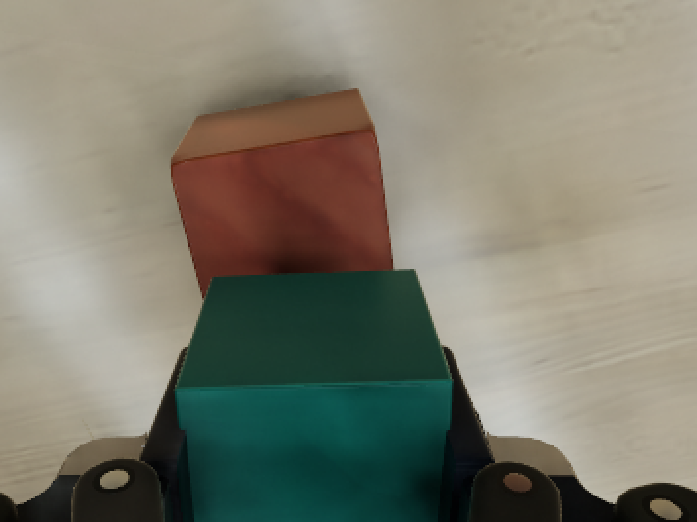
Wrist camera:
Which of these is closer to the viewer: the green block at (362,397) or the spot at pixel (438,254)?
the green block at (362,397)
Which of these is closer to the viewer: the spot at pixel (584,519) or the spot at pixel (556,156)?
the spot at pixel (584,519)
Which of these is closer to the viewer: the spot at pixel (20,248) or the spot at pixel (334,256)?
the spot at pixel (334,256)
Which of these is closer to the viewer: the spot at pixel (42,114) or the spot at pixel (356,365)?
the spot at pixel (356,365)
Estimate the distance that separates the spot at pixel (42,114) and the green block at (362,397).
about 149 mm
